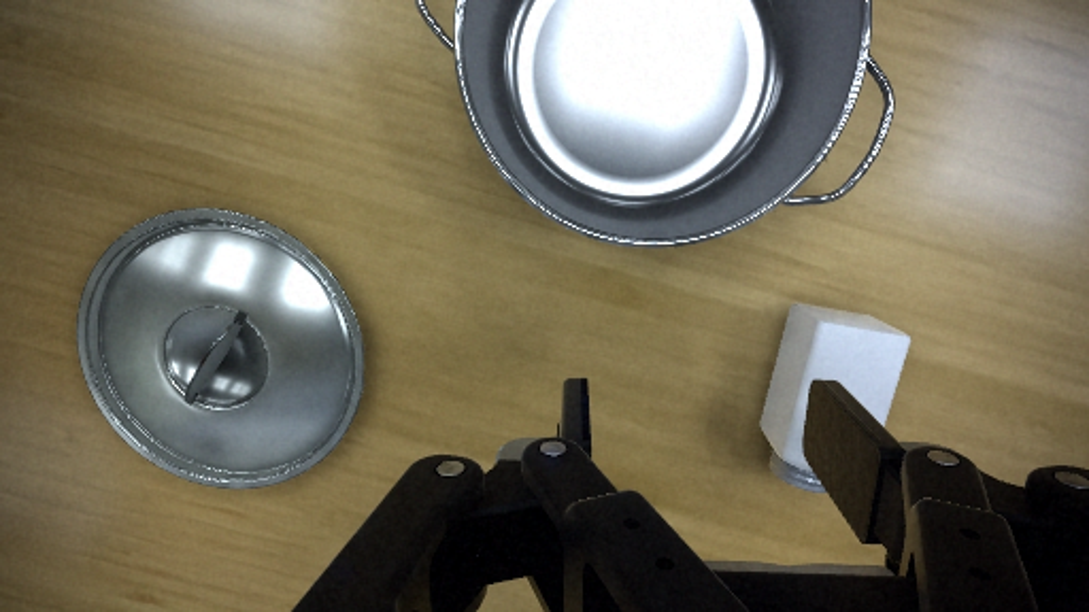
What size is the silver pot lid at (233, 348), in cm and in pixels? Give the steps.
True span ~ 12.3 cm
Opposite edges: (76, 348), (365, 348)
Span in the image = 365 - 76 = 289 px
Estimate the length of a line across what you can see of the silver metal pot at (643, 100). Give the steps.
True span ~ 13.1 cm
Opposite edges: (470, 124), (891, 124)
Span in the image = 891 - 470 = 421 px
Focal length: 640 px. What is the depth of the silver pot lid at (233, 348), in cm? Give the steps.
Depth = focal length * true span / span in the image = 640 * 12.3 / 289 = 27.2 cm
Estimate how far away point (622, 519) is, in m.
0.09
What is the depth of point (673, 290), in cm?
25.8
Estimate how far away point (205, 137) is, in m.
0.25
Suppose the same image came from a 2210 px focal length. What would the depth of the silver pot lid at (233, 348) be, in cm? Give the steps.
Depth = focal length * true span / span in the image = 2210 * 12.3 / 289 = 94.1 cm
